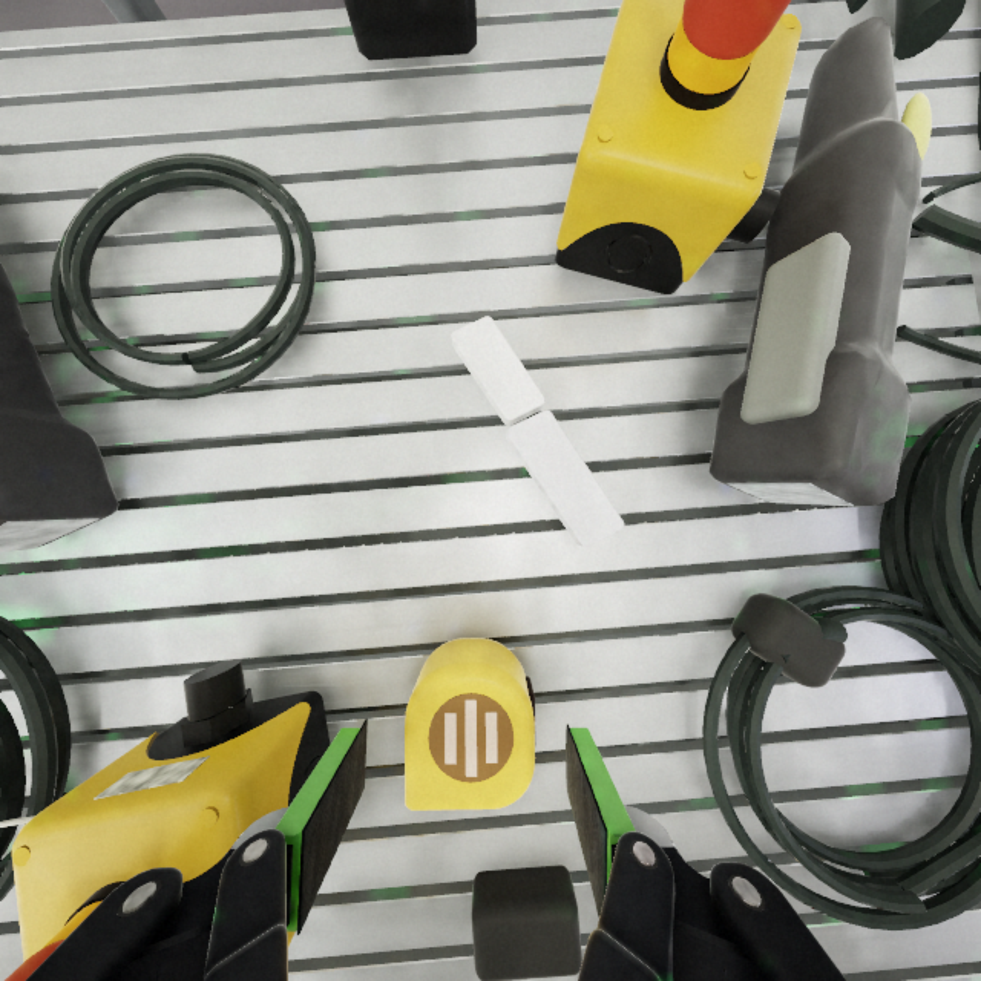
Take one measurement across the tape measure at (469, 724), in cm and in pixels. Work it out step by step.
Real span ≈ 5.4 cm
Edges: (404, 724), (534, 724)
Span in pixels = 534 − 404 = 130 px
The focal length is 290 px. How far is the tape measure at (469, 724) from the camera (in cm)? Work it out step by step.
Distance from the camera = focal length × real span / span in pixels = 290 × 5.4 / 130 = 12.0 cm
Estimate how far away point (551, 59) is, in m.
0.172
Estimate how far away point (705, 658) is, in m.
0.155
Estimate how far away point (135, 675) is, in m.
0.159
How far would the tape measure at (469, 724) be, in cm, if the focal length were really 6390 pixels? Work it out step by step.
Distance from the camera = focal length × real span / span in pixels = 6390 × 5.4 / 130 = 265.4 cm
